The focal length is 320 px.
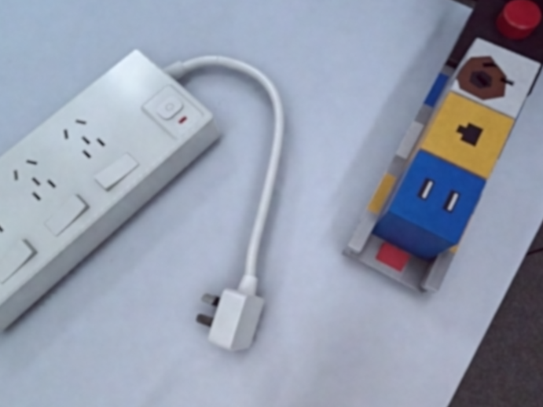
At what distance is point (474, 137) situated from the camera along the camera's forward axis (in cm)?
19.8

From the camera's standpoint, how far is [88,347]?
0.692 feet

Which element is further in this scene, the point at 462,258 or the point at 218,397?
the point at 462,258

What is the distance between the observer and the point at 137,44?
314 mm

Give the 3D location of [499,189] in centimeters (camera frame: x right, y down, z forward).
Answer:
(17.6, -0.6, 24.0)

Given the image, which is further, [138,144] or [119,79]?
[119,79]

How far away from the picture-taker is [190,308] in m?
0.218

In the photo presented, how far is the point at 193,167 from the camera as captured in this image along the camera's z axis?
0.263 metres

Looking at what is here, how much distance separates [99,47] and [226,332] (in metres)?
0.278

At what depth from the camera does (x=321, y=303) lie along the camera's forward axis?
0.214 meters

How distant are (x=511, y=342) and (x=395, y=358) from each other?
776 mm

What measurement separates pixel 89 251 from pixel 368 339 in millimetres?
211

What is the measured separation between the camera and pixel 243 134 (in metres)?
0.272

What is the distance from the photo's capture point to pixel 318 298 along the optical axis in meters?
0.215

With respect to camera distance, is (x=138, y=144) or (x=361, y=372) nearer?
(x=361, y=372)

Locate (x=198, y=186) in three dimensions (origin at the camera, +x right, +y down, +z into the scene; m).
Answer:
(-0.056, -0.008, 0.256)
